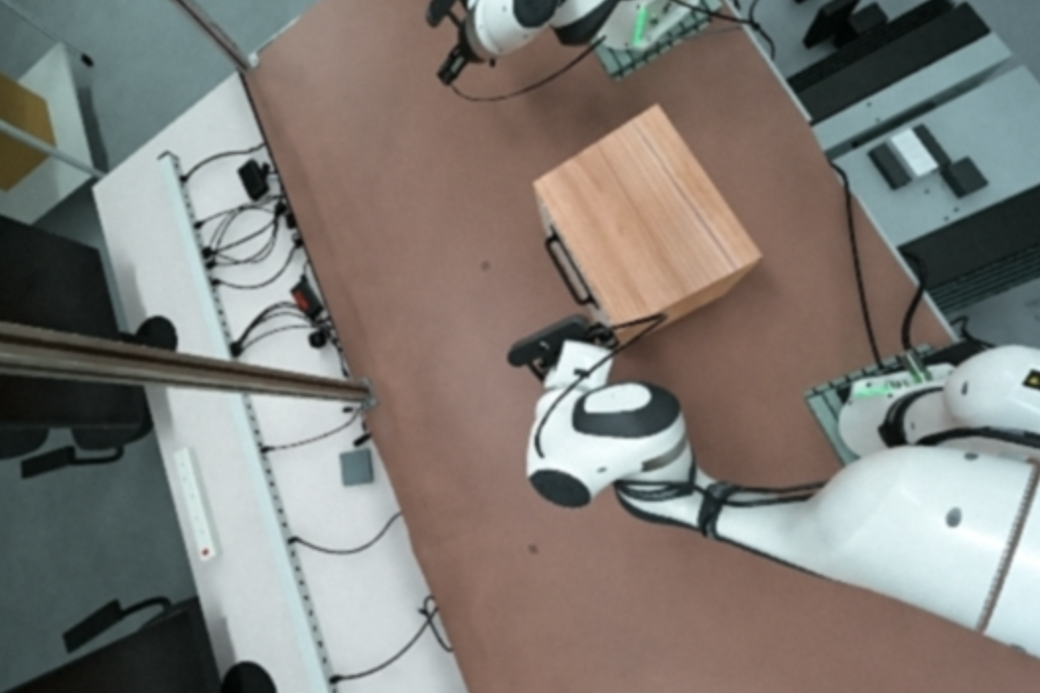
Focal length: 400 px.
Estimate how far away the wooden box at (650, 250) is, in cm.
77.1
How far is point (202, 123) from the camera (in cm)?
134.6
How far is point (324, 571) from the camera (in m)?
1.08
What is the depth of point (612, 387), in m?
0.45
